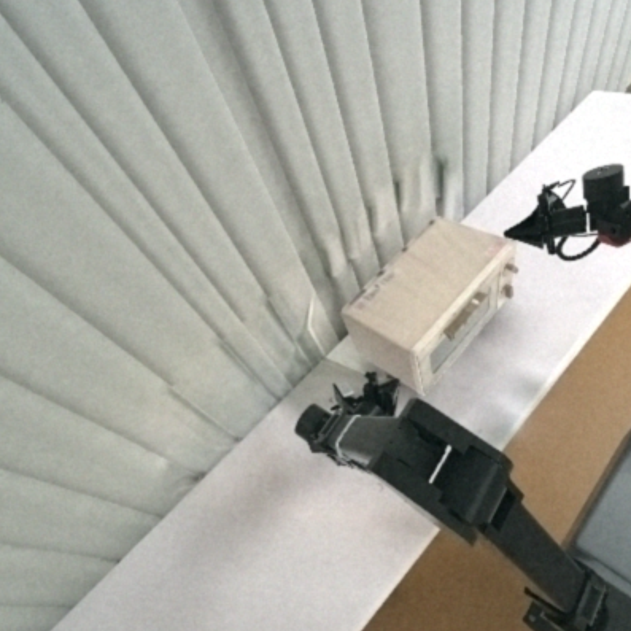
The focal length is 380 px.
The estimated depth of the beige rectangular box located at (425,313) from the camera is 77 cm.
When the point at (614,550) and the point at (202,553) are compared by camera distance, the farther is the point at (202,553).
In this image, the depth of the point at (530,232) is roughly 81 cm.
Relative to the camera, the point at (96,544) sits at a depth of 80 cm.
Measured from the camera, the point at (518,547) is 35 cm away.
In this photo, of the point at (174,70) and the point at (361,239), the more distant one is the point at (361,239).
